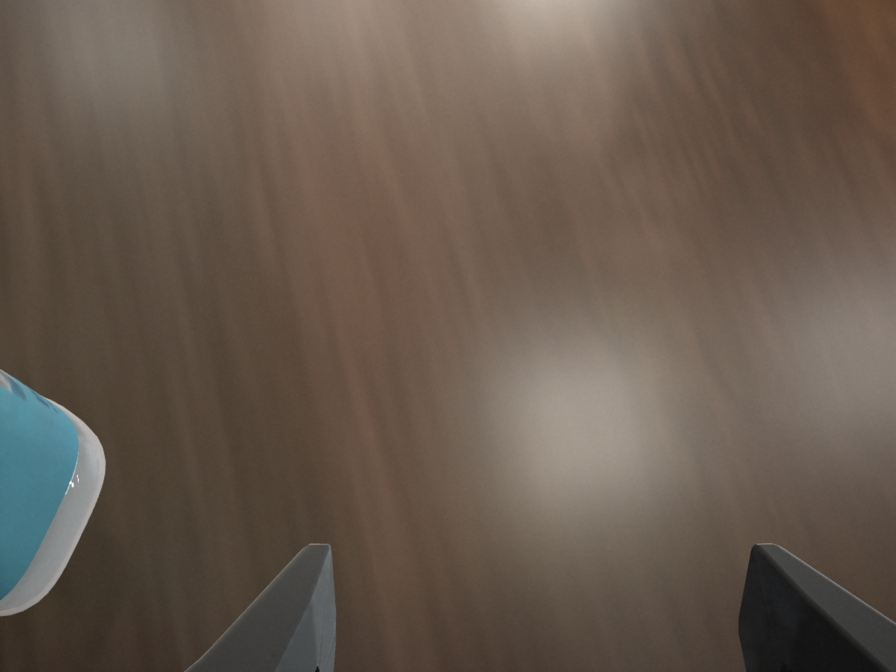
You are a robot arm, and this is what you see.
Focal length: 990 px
Operator: How far should the hand move laterally to line up with the spot at (17, 489) in meters? Return JSON. Use signs: + is right.
Robot: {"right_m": -0.101}
Operator: How far does the TCP still need to travel forward to reach the level of the spot at (38, 462) in meters? Return JSON.
Robot: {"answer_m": 0.080}
Operator: How far left or right should I steer the arm to line up with the spot at (2, 423) in meters? Return JSON. Use signs: + is right.
Robot: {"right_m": -0.099}
